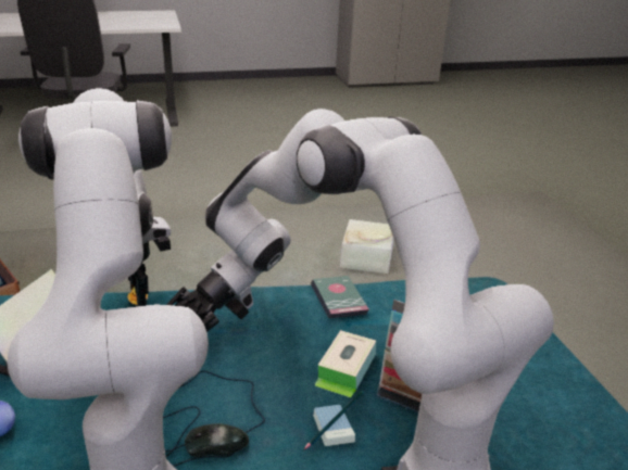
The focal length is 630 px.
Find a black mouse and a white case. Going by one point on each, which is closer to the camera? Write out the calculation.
Black mouse: at (215, 435), depth ≈ 111.8 cm
White case: at (371, 253), depth ≈ 302.3 cm
Depths: 111.8 < 302.3
Closer to the camera: black mouse
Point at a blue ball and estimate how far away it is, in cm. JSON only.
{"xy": [0, 418], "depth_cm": 112.5}
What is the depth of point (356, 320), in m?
1.481
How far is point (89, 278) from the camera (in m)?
0.789
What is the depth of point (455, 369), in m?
0.796
